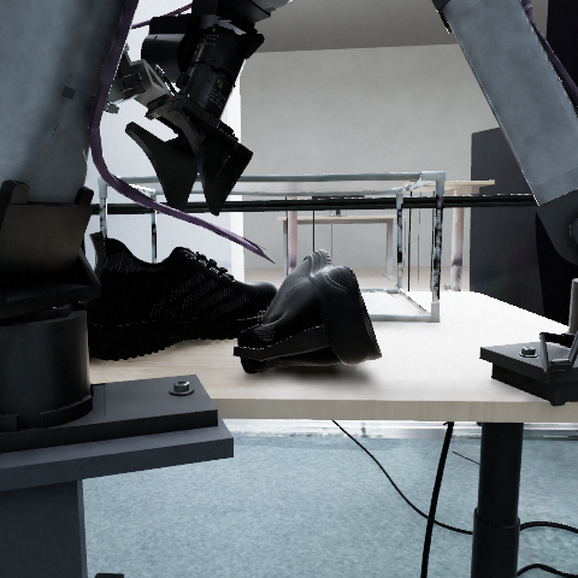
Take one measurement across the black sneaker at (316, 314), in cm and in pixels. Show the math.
True size ≈ 11.7 cm
Edges: (237, 341), (363, 299)
Size in pixels = √((363 − 237)² + (341 − 299)²) = 133 px
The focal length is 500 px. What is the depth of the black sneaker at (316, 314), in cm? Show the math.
Depth = focal length × true size ÷ size in pixels = 500 × 11.7 ÷ 133 = 44.0 cm
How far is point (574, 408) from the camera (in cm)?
38.8
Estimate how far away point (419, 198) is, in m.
1.612
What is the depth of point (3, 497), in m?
0.277
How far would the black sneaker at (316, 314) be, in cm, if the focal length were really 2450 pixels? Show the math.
Depth = focal length × true size ÷ size in pixels = 2450 × 11.7 ÷ 133 = 215.5 cm
